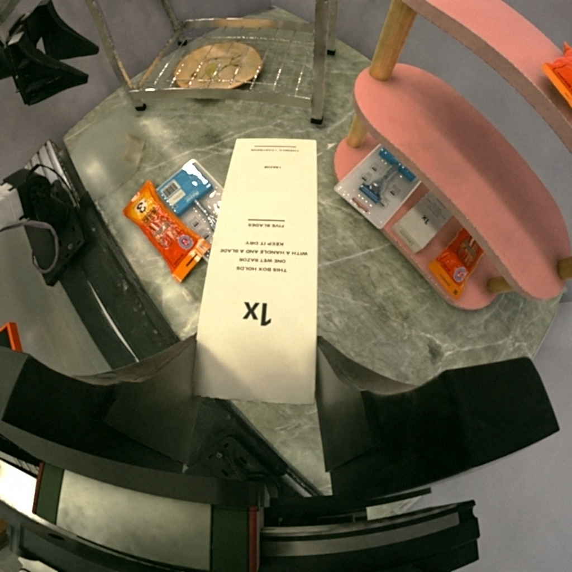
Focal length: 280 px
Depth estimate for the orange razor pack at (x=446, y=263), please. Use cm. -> 41.3
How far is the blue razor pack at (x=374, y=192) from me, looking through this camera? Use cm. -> 42.3
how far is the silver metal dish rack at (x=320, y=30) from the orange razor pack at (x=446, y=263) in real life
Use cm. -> 41.1
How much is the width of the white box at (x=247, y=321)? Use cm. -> 5.5
